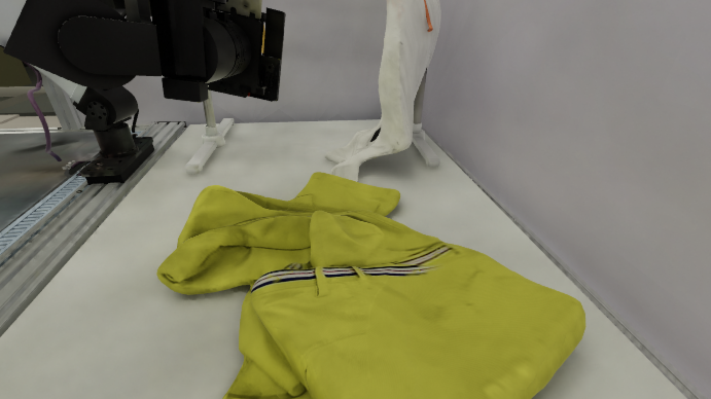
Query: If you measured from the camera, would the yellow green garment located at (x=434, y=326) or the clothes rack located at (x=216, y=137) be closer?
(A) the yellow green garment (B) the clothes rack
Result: A
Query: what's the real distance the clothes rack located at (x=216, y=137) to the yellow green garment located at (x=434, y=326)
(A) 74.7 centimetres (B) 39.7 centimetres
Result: A
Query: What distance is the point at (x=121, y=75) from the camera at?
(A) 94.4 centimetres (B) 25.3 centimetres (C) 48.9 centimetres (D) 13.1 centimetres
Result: B
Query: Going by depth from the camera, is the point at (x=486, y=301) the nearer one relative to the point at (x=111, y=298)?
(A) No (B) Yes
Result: B
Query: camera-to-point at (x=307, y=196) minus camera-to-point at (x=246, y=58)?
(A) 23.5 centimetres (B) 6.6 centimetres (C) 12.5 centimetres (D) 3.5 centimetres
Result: A
